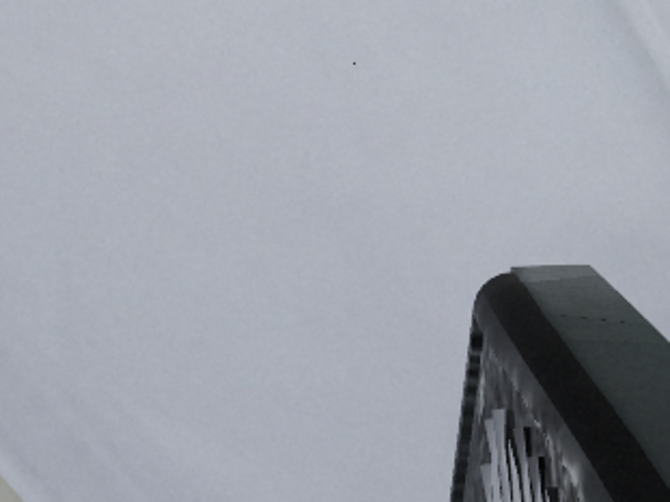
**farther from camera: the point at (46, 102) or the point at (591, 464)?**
Between the point at (46, 102) and the point at (591, 464), the greater distance from the camera belongs to the point at (46, 102).

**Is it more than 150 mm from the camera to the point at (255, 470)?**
Yes.

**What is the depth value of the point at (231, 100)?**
From the lens, the point at (231, 100) is about 292 mm away.

